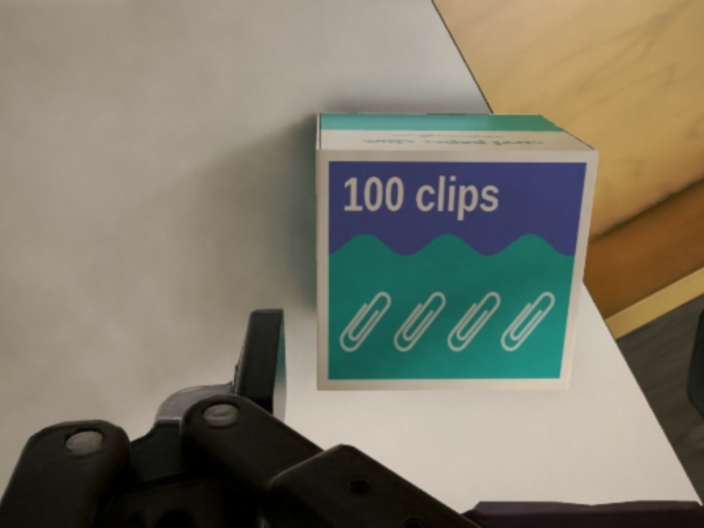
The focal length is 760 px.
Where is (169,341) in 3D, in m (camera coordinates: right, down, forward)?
(-0.066, 0.028, 0.275)

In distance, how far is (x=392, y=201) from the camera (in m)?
0.20

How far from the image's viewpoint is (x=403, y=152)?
0.639 feet

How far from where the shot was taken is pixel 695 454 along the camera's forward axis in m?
1.35

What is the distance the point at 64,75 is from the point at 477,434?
0.20m

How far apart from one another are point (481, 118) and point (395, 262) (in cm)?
6.6

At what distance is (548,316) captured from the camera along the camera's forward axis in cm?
21.3

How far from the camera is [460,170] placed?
19.7 centimetres

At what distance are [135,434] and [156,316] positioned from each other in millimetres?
51

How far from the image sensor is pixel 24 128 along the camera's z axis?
24.7cm

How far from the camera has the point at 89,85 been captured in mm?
242

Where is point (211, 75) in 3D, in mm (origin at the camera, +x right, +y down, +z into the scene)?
(-45, -60, 243)

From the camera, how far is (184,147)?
0.822 ft

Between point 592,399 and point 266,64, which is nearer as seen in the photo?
point 266,64

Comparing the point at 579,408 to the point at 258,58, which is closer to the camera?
the point at 258,58

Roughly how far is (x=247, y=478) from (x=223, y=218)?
170mm

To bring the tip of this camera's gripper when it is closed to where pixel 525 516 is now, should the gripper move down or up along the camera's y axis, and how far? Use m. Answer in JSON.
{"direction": "down", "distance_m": 0.018}

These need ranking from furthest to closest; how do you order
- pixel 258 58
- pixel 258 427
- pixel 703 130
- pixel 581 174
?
pixel 703 130, pixel 258 58, pixel 581 174, pixel 258 427

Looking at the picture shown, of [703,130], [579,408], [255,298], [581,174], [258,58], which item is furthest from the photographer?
[703,130]

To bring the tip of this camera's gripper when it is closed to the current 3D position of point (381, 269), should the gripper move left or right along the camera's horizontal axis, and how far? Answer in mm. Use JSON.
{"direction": "left", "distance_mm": 21}

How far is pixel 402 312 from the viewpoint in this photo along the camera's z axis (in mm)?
211

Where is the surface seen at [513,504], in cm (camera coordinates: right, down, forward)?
(2.1, 3.1, 9.8)

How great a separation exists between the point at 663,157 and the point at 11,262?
13.20 inches

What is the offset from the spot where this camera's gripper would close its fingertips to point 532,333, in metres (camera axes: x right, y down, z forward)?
(0.023, 0.006, 0.043)

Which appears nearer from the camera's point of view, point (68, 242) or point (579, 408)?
point (68, 242)

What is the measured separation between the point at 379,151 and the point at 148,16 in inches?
3.74

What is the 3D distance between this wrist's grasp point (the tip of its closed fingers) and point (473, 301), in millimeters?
39
